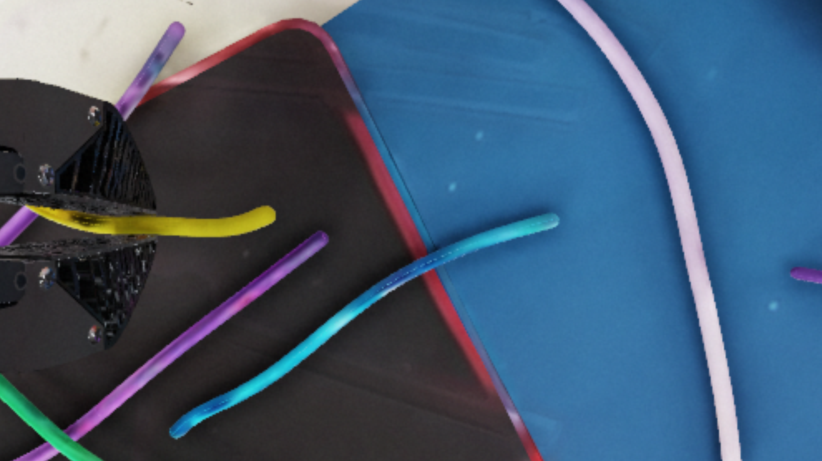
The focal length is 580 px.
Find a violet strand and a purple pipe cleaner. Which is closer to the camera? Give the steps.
Violet strand: at (814, 277), depth: about 21.0 cm
Purple pipe cleaner: at (77, 431), depth: about 23.6 cm
Compare the depths: 21.0 < 23.6
Closer to the camera: violet strand
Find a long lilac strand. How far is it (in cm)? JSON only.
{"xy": [587, 15], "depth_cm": 21.5}
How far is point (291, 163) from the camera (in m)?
0.234
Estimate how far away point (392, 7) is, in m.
0.231
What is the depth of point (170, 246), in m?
0.239
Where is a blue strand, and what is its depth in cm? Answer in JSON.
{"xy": [313, 342], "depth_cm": 22.8}
